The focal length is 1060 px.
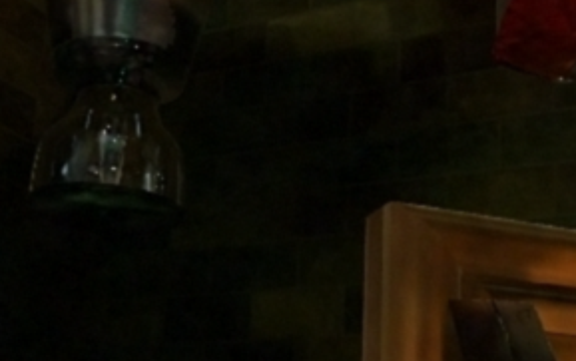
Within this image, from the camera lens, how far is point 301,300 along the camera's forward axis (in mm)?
1003

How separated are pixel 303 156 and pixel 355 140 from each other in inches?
2.24

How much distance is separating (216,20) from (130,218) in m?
0.29

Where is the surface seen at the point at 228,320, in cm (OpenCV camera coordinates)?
(-5.9, 13.7, 103.5)

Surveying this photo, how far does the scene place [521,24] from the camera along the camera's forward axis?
0.64m

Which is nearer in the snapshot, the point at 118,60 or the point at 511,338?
the point at 511,338

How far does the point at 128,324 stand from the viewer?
109.0cm

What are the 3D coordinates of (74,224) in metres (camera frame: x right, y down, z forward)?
(-0.200, 0.041, 0.999)

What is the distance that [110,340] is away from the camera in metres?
1.09

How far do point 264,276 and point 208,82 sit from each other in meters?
0.23

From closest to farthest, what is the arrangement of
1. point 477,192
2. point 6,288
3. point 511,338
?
point 511,338 < point 477,192 < point 6,288

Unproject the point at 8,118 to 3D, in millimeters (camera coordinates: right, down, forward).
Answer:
(-276, -61, 1059)

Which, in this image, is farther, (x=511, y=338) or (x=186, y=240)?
(x=186, y=240)

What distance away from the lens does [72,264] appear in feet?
3.67

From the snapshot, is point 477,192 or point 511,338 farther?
point 477,192

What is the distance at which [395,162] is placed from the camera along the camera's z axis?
1001 millimetres

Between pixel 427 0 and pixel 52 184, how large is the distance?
403mm

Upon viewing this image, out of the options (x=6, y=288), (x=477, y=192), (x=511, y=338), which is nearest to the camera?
(x=511, y=338)

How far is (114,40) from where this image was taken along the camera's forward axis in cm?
94.8

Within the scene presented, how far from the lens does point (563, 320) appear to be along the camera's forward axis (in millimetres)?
184

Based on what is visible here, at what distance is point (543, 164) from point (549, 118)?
0.141 feet

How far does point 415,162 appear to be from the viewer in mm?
991

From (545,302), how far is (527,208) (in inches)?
29.88
